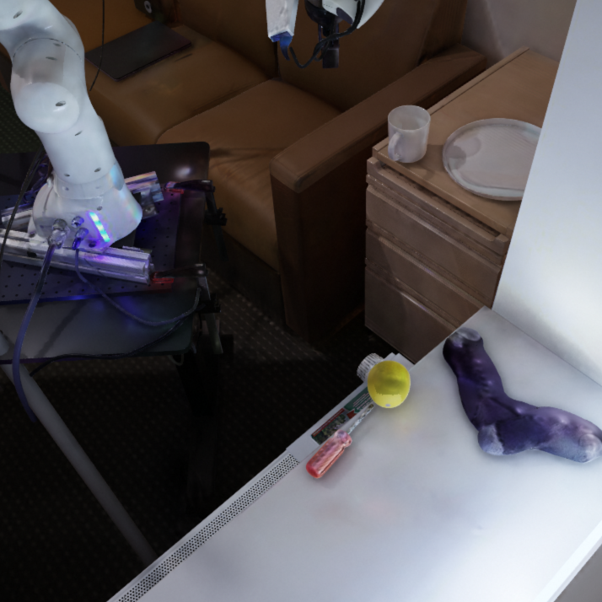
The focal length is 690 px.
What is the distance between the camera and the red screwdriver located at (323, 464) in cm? About 101 centimetres.
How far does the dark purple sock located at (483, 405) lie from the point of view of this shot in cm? Estimated at 106 centimetres.
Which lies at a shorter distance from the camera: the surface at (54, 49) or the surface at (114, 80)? The surface at (54, 49) is in front.
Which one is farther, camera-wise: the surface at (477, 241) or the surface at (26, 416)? Looks like the surface at (26, 416).
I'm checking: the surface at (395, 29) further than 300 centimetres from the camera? No.
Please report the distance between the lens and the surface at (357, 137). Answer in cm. It's about 167 centimetres away.
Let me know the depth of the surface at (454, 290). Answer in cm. It's roughly 162 centimetres from the lens.
